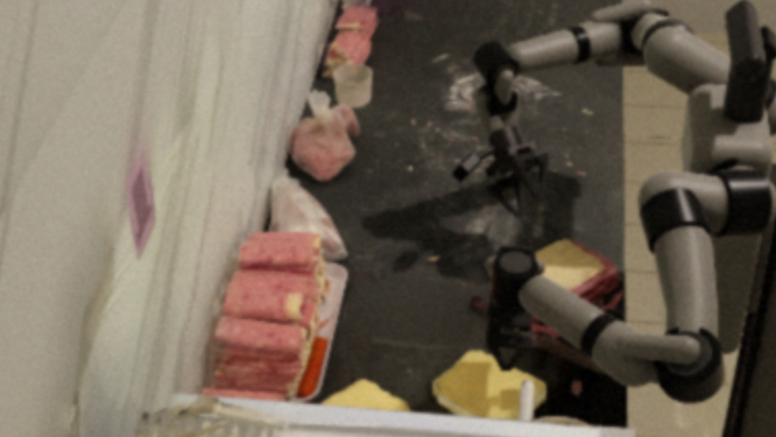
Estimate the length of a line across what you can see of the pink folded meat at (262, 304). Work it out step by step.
True size ≈ 11.8 cm
Endpoints: (225, 302), (299, 307)
Size in the image = sqrt((299 - 225)^2 + (307 - 302)^2) = 74 px
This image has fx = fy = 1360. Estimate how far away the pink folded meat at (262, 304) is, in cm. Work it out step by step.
Distance = focal length * true size / size in the image = 1360 * 11.8 / 74 = 216.9 cm
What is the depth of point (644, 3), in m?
2.36
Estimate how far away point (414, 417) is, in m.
1.62
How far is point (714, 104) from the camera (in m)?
2.04
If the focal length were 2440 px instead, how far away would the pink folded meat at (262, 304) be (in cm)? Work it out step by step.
Distance = focal length * true size / size in the image = 2440 * 11.8 / 74 = 389.1 cm
